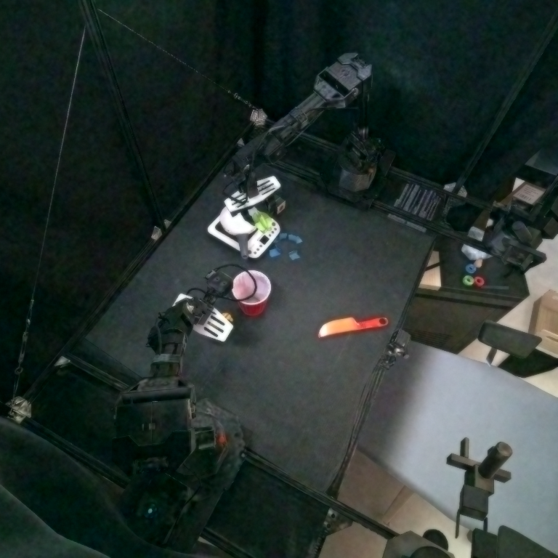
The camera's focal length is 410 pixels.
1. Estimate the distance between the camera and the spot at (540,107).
110.9 centimetres
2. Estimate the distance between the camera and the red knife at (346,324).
111.7 centimetres
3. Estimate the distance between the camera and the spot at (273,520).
88.2 centimetres
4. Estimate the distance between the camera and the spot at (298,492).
91.0 centimetres
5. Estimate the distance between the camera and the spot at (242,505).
89.4 centimetres
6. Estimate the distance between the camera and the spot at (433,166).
138.8 centimetres
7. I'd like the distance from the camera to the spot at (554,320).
200.9 centimetres
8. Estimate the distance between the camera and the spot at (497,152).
123.1 centimetres
